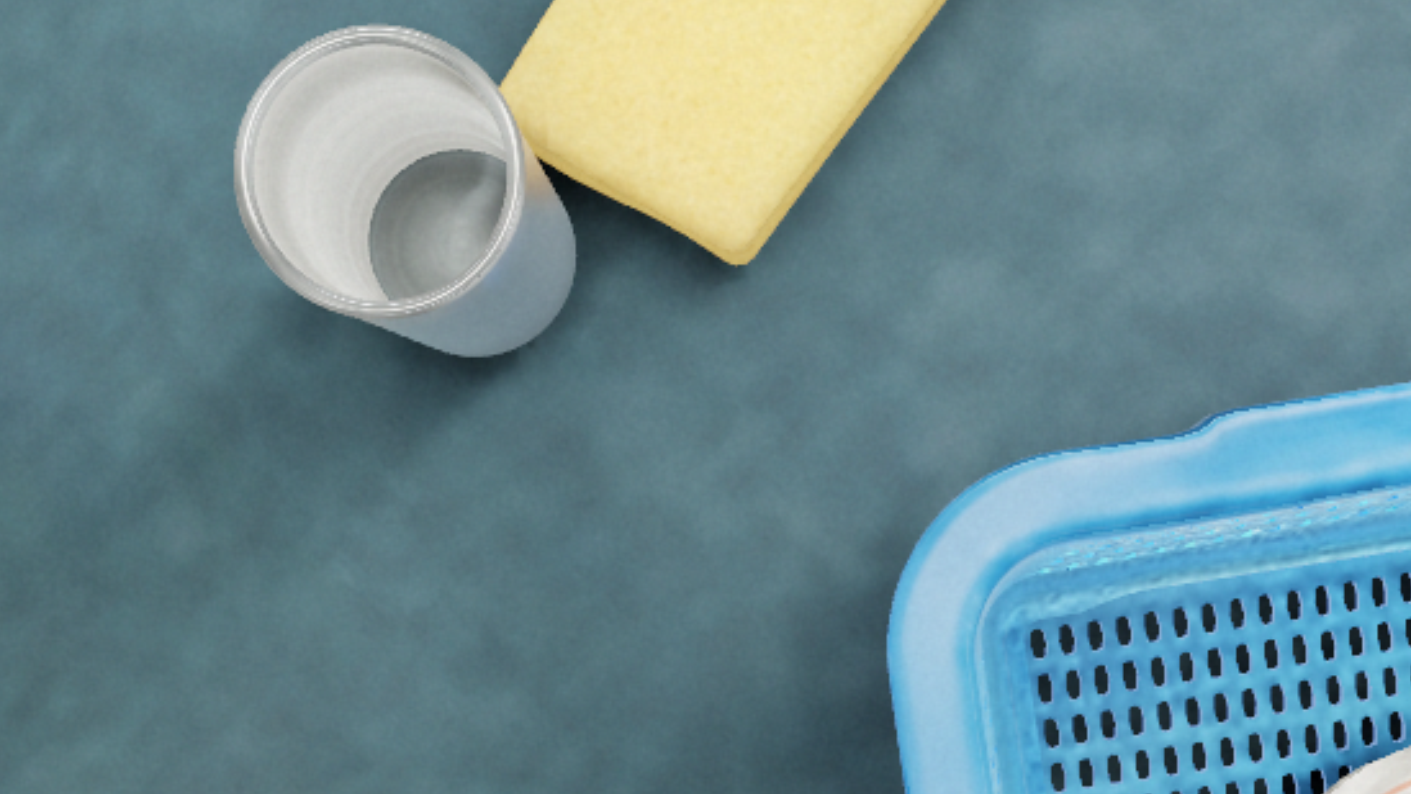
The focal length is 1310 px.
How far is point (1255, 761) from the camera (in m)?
0.351
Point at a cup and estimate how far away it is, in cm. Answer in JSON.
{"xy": [443, 237], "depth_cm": 32.5}
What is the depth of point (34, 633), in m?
0.345
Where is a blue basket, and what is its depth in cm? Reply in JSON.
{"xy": [1319, 466], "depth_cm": 24.1}
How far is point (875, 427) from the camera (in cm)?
34.5
